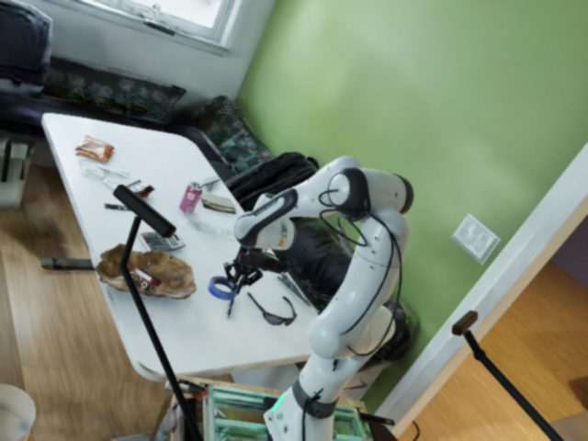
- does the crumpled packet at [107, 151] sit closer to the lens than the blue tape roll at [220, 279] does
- no
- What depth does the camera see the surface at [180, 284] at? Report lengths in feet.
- about 5.4ft
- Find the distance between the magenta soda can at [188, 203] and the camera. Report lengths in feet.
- about 6.8ft
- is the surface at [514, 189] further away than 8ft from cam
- no
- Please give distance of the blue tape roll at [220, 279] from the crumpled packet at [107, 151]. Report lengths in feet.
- about 3.1ft
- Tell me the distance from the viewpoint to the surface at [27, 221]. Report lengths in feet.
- about 9.0ft
